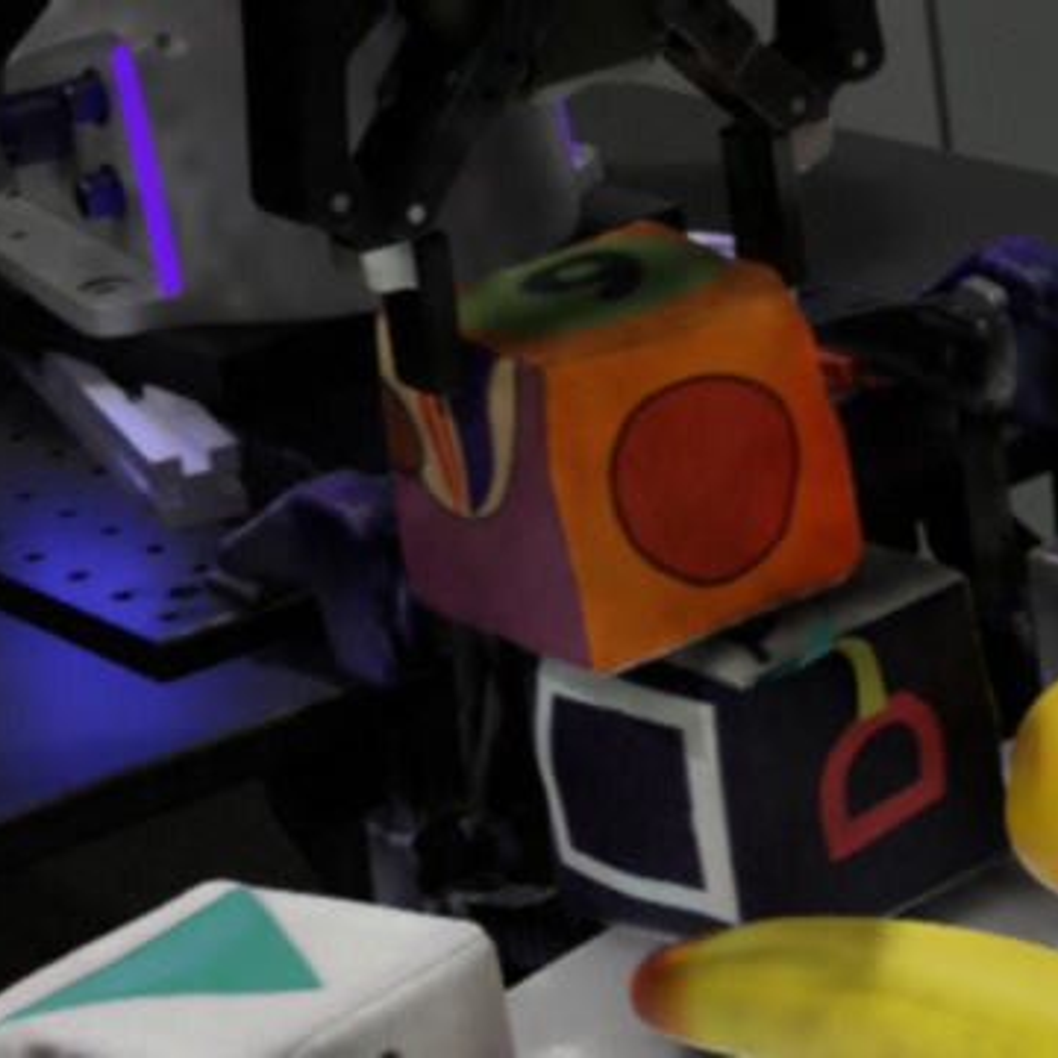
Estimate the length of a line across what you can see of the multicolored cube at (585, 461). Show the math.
Physical size ≈ 10.6 cm
Edges: (400, 525), (822, 381)
Size in pixels = √((822 − 400)² + (525 − 381)²) = 446 px
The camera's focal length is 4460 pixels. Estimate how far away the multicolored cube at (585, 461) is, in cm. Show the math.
Distance from the camera = focal length × physical size ÷ size in pixels = 4460 × 10.6 ÷ 446 = 106.0 cm
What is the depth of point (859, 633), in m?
1.021
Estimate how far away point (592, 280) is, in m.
1.015
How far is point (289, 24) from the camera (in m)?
0.938
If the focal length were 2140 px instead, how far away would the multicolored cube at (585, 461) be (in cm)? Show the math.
Distance from the camera = focal length × physical size ÷ size in pixels = 2140 × 10.6 ÷ 446 = 50.9 cm
